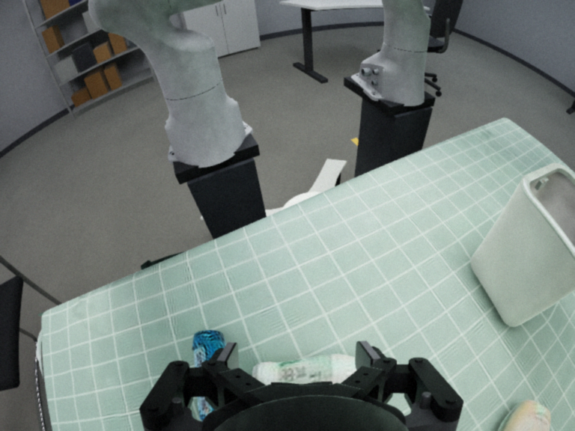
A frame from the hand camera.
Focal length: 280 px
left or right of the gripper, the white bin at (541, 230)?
Right, that's it.
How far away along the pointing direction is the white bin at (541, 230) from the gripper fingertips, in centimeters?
0.8 cm forward.
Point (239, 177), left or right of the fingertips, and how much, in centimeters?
10.4 cm left to line up with point (239, 177).
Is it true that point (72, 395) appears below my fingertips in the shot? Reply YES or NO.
YES.
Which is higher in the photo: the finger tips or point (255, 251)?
Point (255, 251) is higher in the photo.
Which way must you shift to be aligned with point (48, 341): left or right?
Left, judging by the image.
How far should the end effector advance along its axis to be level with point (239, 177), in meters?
0.345 m in the pointing direction.
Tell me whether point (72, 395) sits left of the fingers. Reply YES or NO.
YES.
